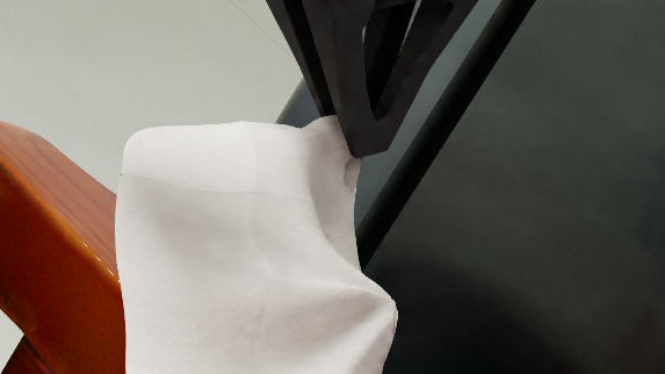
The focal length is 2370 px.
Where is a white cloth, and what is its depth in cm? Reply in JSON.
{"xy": [222, 274], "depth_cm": 73.8}
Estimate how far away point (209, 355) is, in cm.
73.3
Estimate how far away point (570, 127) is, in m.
0.894
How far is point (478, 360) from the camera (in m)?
0.909
